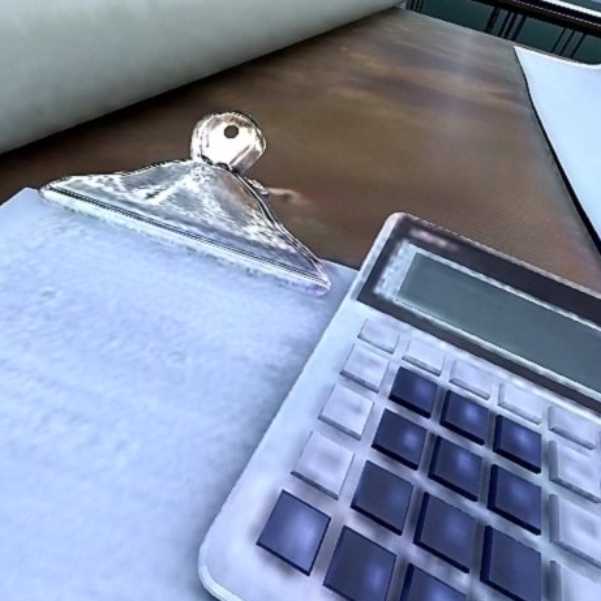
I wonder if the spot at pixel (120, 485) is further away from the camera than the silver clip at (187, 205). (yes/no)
No
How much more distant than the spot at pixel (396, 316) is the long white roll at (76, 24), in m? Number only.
0.055
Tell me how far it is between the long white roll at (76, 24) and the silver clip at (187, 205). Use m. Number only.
0.114
